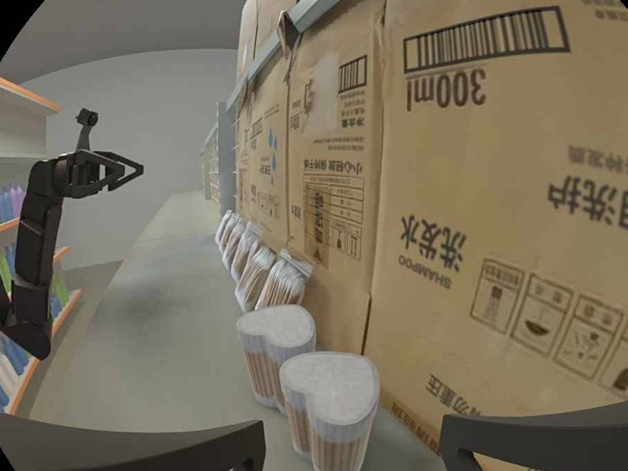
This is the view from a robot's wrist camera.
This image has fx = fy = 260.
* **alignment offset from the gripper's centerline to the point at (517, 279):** 2.8in to the right, 2.1in up
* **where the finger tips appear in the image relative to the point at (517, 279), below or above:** below
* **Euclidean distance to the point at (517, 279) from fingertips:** 3.6in
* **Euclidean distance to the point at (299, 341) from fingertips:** 3.3in
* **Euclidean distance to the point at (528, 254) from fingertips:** 3.8in
